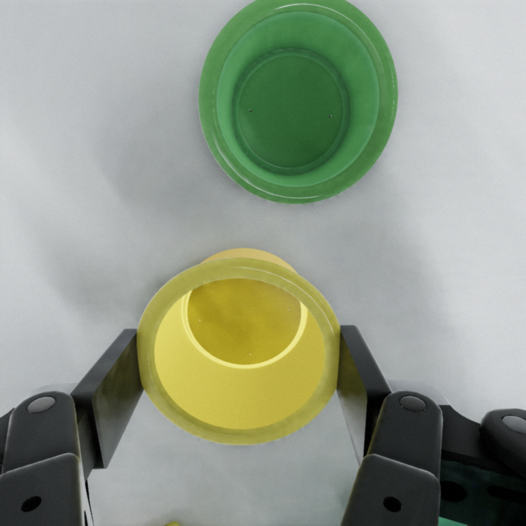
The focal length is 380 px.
the small green container seen at (282,67) left/right of gripper: Right.
the small green container seen at (282,67) axial distance ahead of gripper: 0.026 metres.
